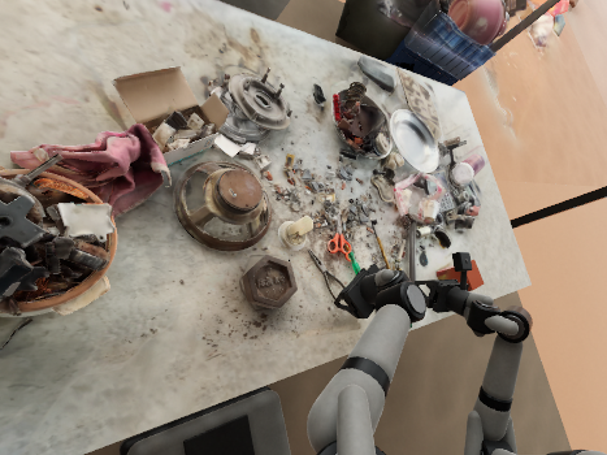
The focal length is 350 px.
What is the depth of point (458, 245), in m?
1.25
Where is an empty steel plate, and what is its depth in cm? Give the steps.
Position in the image: (424, 159)
Opposite edges: (399, 109), (430, 172)
Size in the image = sqrt((430 - 399)^2 + (172 - 109)^2) = 70 px
Physical size: about 24.7 cm
Distance = focal length * physical size / size in the image = 350 * 24.7 / 70 = 123.5 cm
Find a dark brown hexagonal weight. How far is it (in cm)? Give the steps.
Position in the image: (274, 287)
Opposite edges: (244, 288), (294, 275)
Size in the image = sqrt((294 - 244)^2 + (288 - 275)^2) = 52 px
Physical size: about 10.6 cm
Distance = focal length * physical size / size in the image = 350 * 10.6 / 52 = 71.3 cm
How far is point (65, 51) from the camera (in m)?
0.66
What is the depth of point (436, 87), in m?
1.52
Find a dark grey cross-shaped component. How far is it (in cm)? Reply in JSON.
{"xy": [0, 221], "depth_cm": 44.0}
